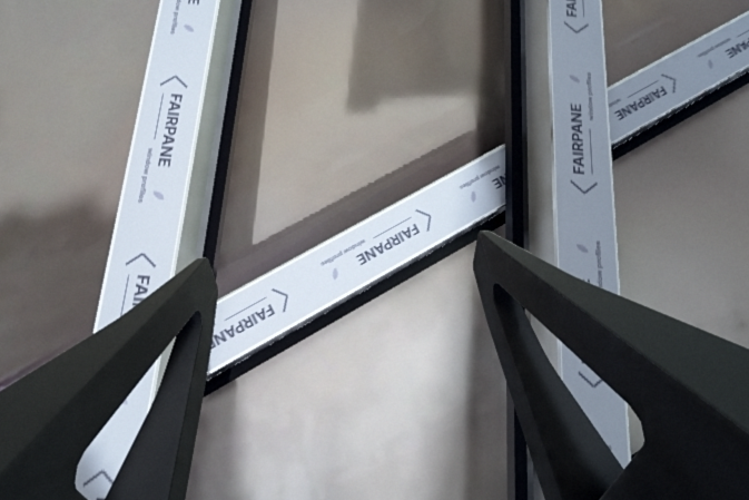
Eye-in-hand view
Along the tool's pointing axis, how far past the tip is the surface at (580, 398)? 1.2 centimeters.
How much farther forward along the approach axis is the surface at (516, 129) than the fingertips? 13.3 centimeters.
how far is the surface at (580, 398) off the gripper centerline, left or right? 11.5 centimeters to the right.
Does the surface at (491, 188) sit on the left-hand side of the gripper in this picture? No.
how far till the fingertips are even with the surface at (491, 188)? 11.5 centimeters.
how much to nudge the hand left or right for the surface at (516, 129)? 11.2 centimeters to the right.
